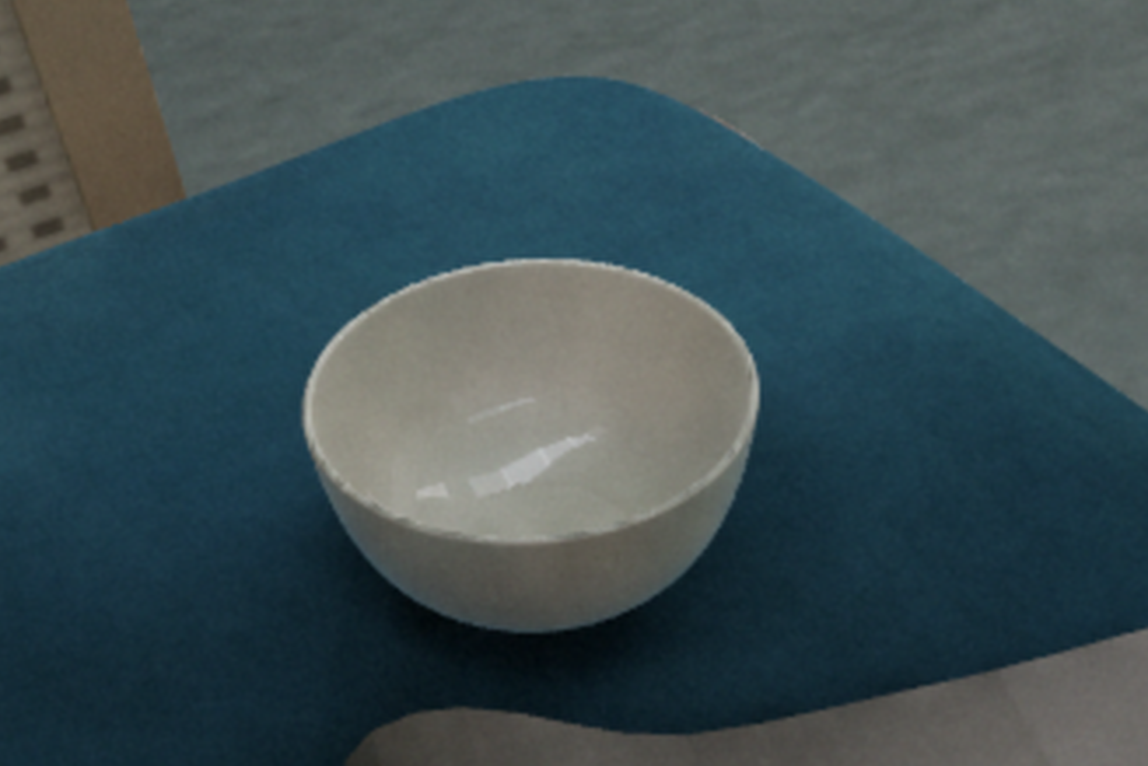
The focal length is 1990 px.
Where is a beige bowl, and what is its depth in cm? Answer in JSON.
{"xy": [498, 445], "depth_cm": 57.1}
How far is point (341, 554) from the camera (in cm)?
56.0
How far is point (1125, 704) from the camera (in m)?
0.50
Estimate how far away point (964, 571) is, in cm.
54.4
